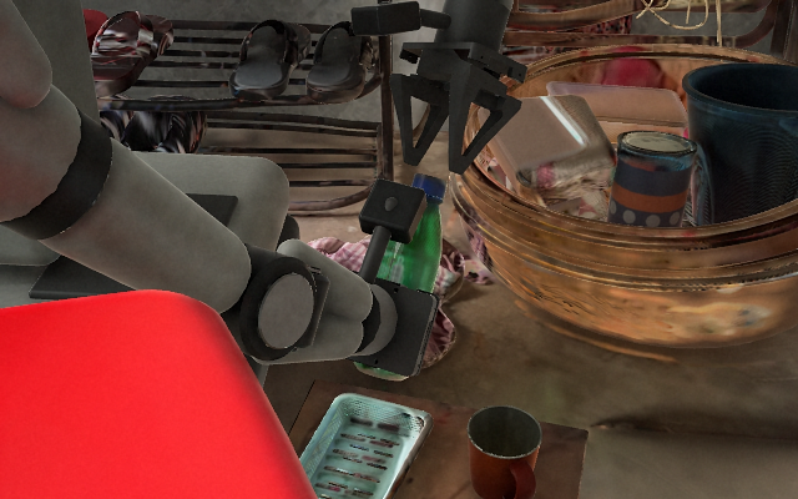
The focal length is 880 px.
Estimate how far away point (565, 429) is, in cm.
84.3
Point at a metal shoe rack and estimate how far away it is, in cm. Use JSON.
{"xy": [384, 161], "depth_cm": 135.6}
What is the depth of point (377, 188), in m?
0.682
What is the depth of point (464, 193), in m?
1.123
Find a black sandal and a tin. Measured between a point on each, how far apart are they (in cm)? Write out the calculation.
Black sandal: pixel (333, 50), depth ≈ 131.3 cm
Tin: pixel (657, 184), depth ≈ 100.6 cm
Difference in the image plane ≈ 45.4 cm
Depth difference = 131.3 - 100.6 = 30.7 cm
Straight-line distance = √(difference in the image plane² + depth difference²) = √(45.4² + 30.7²) = 54.8 cm
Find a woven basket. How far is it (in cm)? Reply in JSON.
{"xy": [575, 288], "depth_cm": 101.3}
